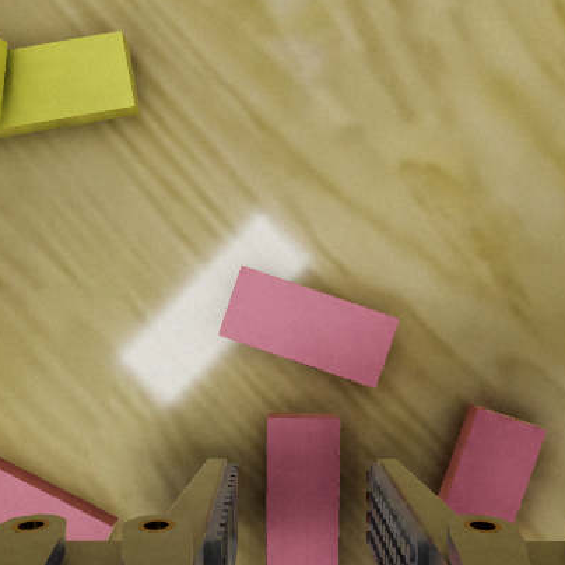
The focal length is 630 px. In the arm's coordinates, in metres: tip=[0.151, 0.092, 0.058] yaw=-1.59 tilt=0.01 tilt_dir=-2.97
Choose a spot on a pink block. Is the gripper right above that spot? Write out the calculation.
Pink block: at (313, 518)
Spot straight below the gripper: (300, 491)
Gap right in the image: about 0.004 m
Gap up in the image: about -0.008 m
Image right, in the arm's axes = (cos(yaw), sin(yaw)) = (cos(-1.59), sin(-1.59)) = (-0.019, -1.000)
Image up, in the arm's axes = (-sin(yaw), cos(yaw)) = (1.000, -0.019)
Move = gap right * image right + gap up * image up = 0.004 * (-0.019, -1.000) + (-0.008) * (1.000, -0.019) = (-0.008, -0.004) m
New position = tip + move = (0.151, 0.092) + (-0.008, -0.004) = (0.143, 0.088) m
Distance to move = sqrt((-0.008)^2 + (-0.004)^2) = 0.009 m
Lined up (within 0.02 m)? 0.009 < 0.02, so yes
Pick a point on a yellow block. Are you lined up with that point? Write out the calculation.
Yellow block: at (106, 91)
Spot straight below the gripper: (300, 491)
Gap right in the image: about -0.052 m
Gap up in the image: about 0.107 m
Image right, in the arm's axes = (cos(yaw), sin(yaw)) = (cos(-1.59), sin(-1.59)) = (-0.019, -1.000)
Image up, in the arm's axes = (-sin(yaw), cos(yaw)) = (1.000, -0.019)
Move = gap right * image right + gap up * image up = -0.052 * (-0.019, -1.000) + 0.107 * (1.000, -0.019) = (0.108, 0.050) m
New position = tip + move = (0.151, 0.092) + (0.108, 0.050) = (0.259, 0.142) m
Distance to move = sqrt(0.108^2 + 0.050^2) = 0.119 m
Lined up (within 0.02 m)? 0.119 >= 0.02, so no
